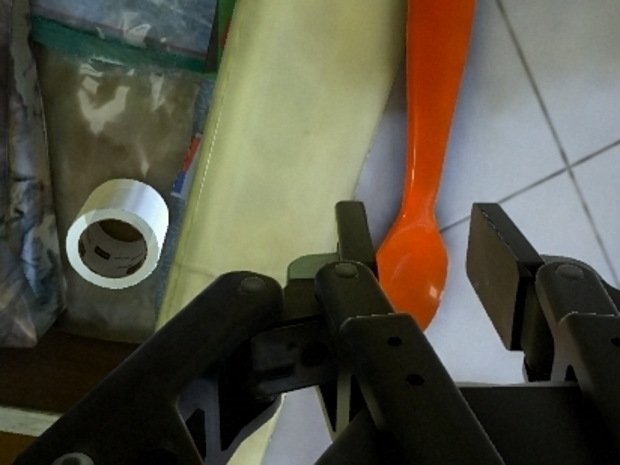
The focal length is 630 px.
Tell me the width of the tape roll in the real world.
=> 0.055 m
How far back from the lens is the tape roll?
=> 0.418 m
